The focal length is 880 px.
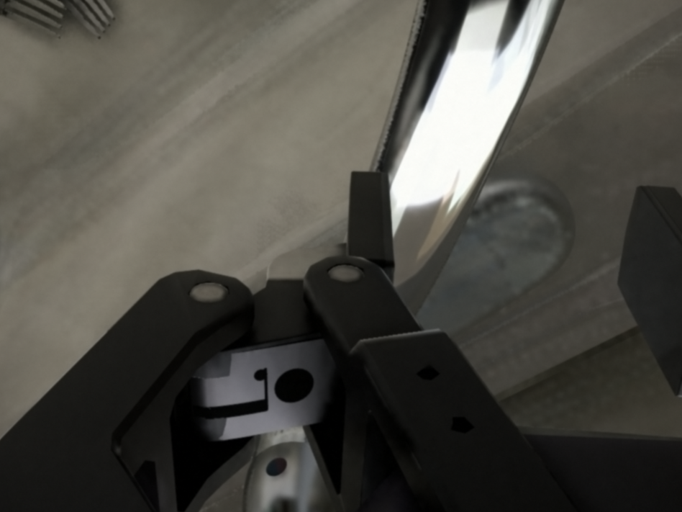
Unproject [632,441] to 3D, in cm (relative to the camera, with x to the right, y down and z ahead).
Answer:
(3.2, 2.1, 9.8)

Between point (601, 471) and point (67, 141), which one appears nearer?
point (601, 471)

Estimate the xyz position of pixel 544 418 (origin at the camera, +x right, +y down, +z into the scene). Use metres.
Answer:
(0.101, 0.081, 0.437)

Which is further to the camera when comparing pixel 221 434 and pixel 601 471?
pixel 221 434

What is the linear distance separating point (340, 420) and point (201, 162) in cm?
39.3

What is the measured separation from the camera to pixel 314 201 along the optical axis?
39.8 cm

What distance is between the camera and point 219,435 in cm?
12.0

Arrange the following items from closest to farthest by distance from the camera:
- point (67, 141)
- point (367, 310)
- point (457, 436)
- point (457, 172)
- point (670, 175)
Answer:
point (457, 436) < point (367, 310) < point (457, 172) < point (670, 175) < point (67, 141)

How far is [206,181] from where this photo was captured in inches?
19.12

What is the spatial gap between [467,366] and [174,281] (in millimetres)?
43

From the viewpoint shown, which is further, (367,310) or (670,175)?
(670,175)

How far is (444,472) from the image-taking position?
3.18 inches

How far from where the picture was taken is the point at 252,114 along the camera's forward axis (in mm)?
501

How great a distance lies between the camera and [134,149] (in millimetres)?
555

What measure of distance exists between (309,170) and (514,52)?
0.258 metres

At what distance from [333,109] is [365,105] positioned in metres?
0.024

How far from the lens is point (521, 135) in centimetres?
34.7

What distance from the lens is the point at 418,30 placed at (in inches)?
6.57

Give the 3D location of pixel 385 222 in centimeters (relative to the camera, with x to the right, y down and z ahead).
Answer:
(0.7, -0.5, 14.2)

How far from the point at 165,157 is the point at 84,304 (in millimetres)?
106

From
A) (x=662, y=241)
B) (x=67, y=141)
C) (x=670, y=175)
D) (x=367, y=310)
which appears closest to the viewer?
(x=367, y=310)

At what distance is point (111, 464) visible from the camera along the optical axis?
0.086 meters

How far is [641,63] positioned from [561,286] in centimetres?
10.5
